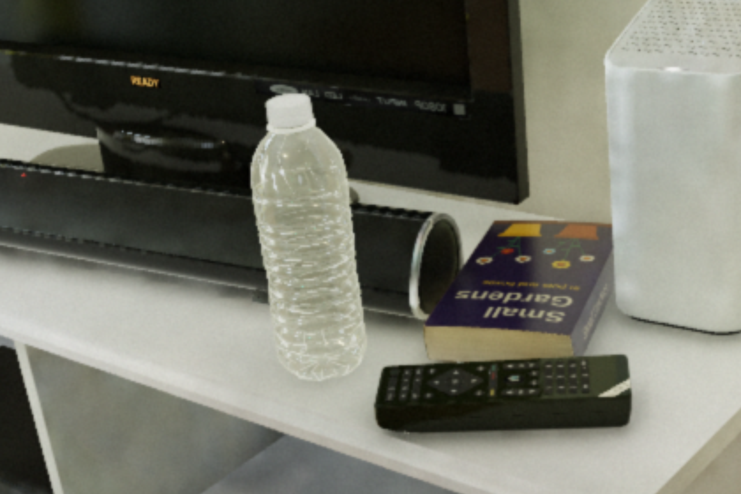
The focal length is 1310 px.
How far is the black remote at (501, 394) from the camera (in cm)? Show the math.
True span ≈ 15.8 cm
Edges: (376, 398), (631, 390)
Span in pixels = √((631 - 376)² + (398 - 390)²) = 255 px
Distance from the camera = focal length · true span / span in pixels = 1310 · 15.8 / 255 = 81.2 cm
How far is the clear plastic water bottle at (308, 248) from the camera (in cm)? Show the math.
True span ≈ 17.2 cm
Edges: (290, 127), (328, 377)
Span in pixels = √((328 - 290)² + (377 - 127)²) = 253 px
Distance from the camera = focal length · true span / span in pixels = 1310 · 17.2 / 253 = 89.1 cm
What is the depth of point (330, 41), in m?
1.094
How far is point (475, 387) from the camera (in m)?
0.829
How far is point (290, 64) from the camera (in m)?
1.133
